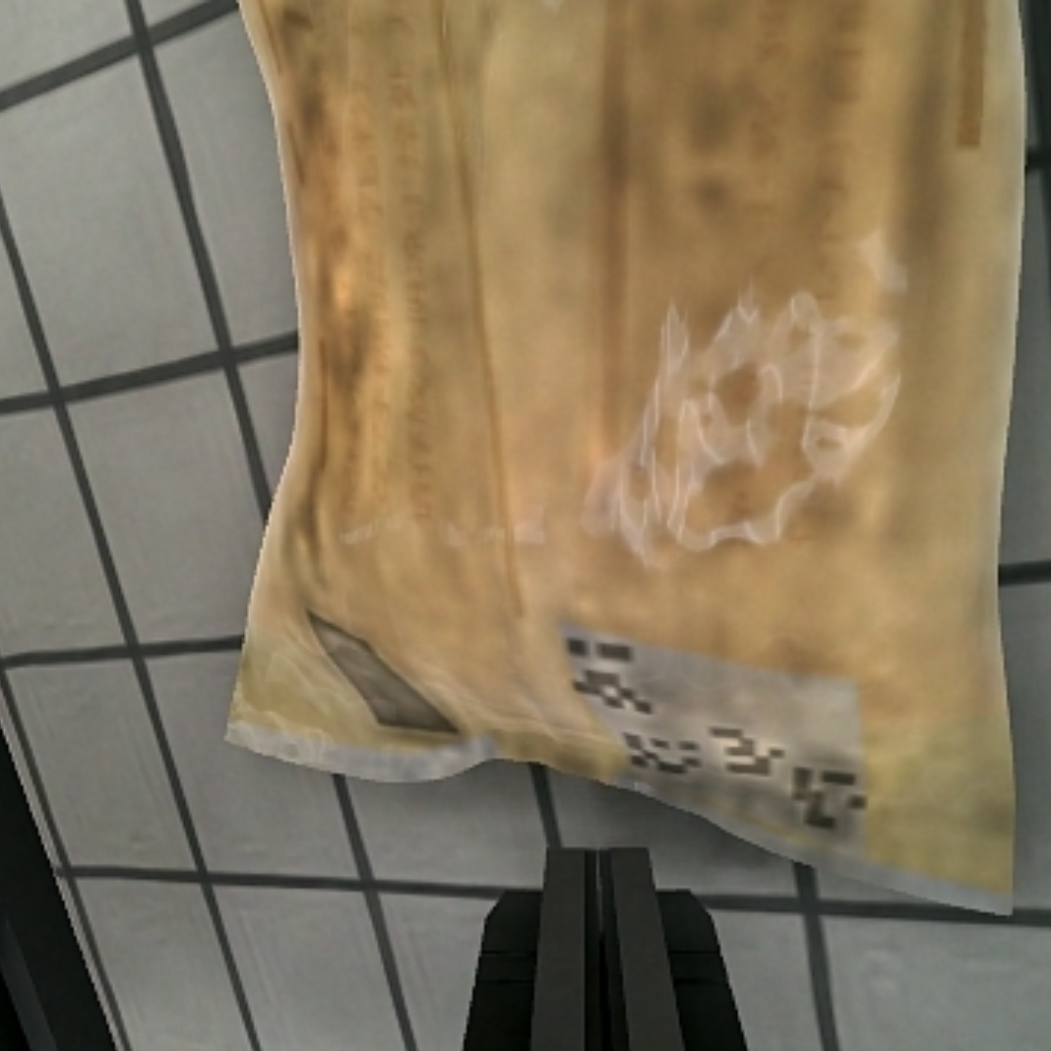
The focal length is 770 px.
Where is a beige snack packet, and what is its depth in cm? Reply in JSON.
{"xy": [588, 340], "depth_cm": 7.1}
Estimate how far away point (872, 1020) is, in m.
0.11
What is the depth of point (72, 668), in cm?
15.1
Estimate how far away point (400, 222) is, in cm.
7.5
